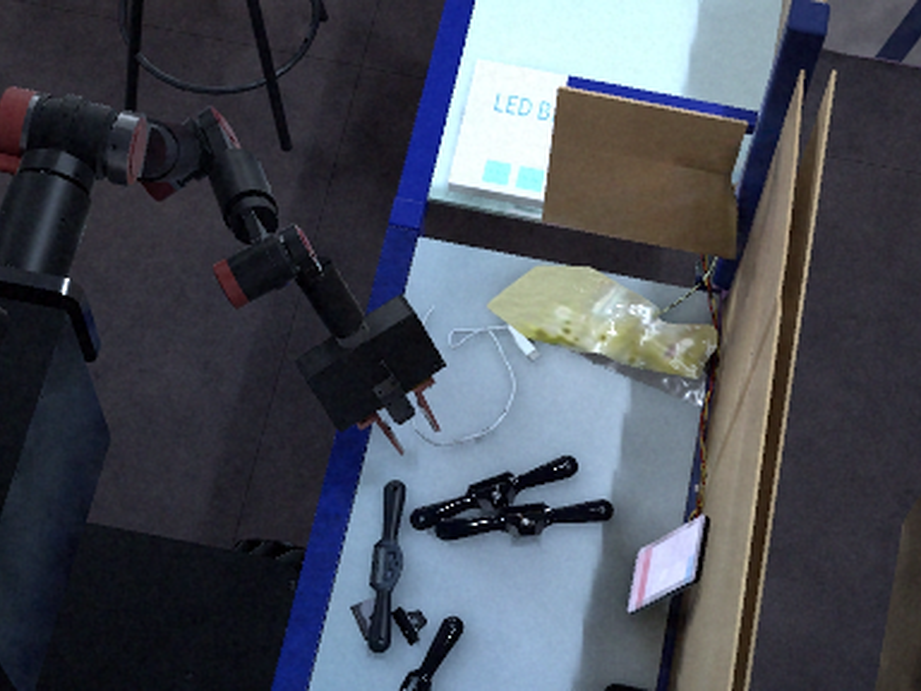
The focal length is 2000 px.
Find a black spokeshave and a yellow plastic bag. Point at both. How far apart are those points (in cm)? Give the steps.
Black spokeshave: at (396, 500), depth ≈ 231.1 cm
Yellow plastic bag: at (643, 346), depth ≈ 241.7 cm
Difference in the image plane ≈ 34.0 cm
Depth difference = 241.7 - 231.1 = 10.6 cm
Distance = √(difference in the image plane² + depth difference²) = √(34.0² + 10.6²) = 35.6 cm
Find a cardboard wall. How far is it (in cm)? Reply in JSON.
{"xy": [749, 344], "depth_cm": 210.4}
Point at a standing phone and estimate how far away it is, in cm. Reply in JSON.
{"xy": [651, 577], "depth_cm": 225.1}
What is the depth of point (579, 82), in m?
2.144
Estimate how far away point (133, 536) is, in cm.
274.1
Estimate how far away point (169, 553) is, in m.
2.734
